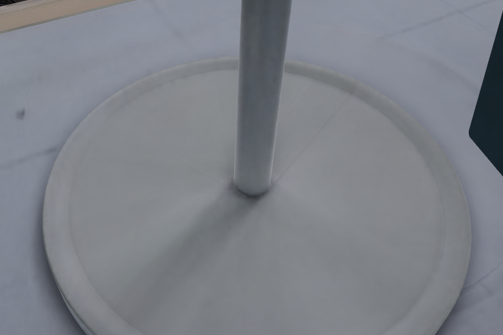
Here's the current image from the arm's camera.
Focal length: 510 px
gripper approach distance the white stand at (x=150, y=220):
114 mm
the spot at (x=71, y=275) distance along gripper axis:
84 mm
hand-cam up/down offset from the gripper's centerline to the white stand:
down by 124 mm
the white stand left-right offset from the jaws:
left by 30 mm
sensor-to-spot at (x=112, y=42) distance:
363 mm
